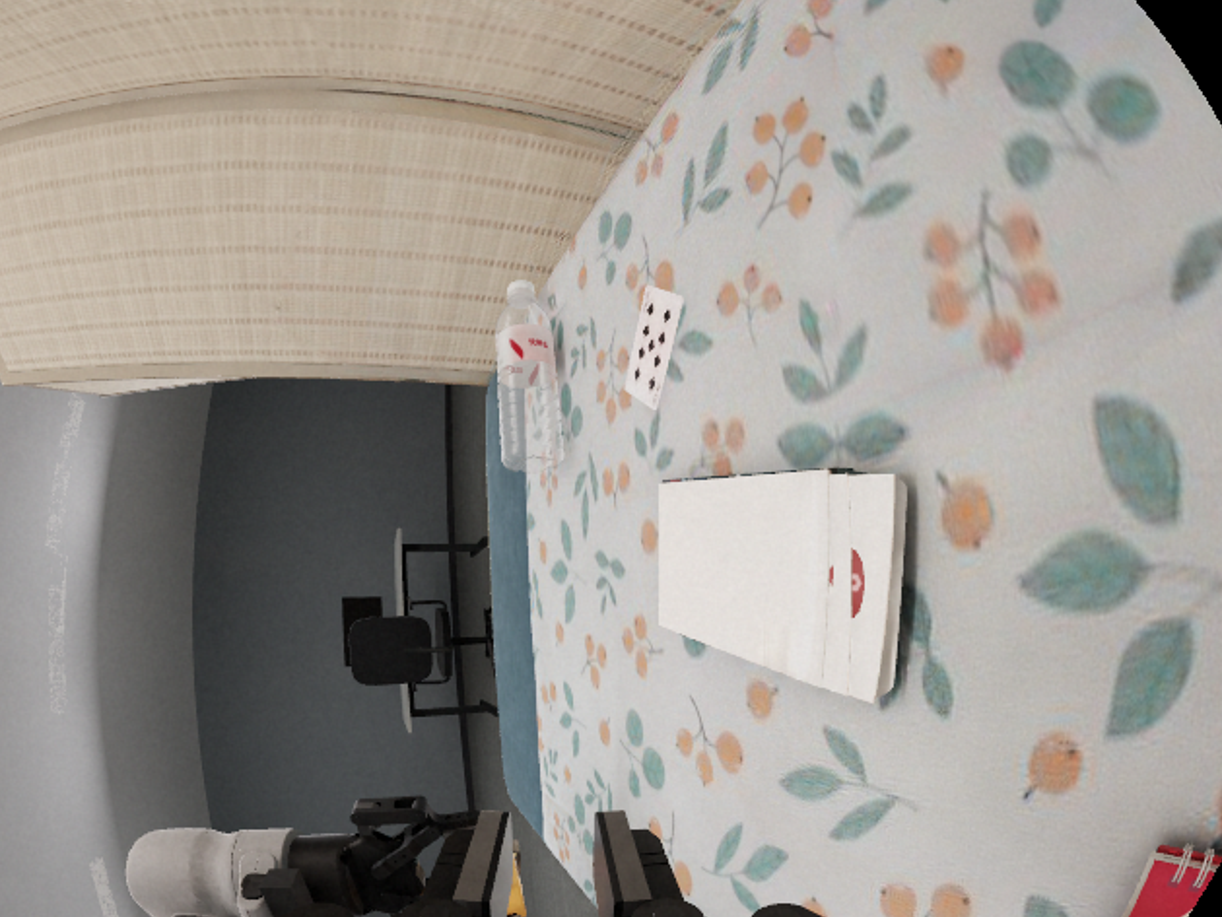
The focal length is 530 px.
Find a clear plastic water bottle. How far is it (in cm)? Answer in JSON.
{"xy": [535, 407], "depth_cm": 51.5}
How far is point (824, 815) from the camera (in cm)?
20.1
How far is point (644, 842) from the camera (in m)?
0.096
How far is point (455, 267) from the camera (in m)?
0.727
